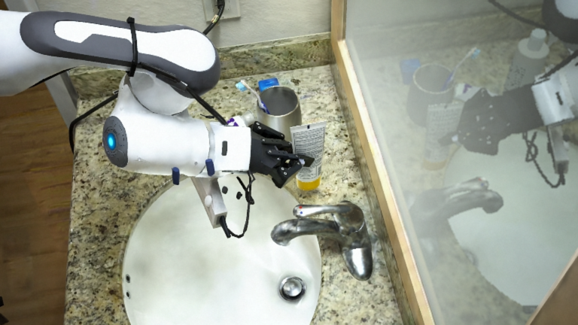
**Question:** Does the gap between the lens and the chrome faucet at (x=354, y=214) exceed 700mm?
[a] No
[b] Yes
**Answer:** [b] Yes

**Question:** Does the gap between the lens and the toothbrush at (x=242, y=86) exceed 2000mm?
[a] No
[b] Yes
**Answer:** [a] No

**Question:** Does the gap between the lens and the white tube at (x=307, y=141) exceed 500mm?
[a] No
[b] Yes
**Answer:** [b] Yes

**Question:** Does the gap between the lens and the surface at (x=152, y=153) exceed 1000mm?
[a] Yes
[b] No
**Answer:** [b] No

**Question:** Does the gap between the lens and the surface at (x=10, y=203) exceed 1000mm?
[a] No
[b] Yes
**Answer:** [b] Yes

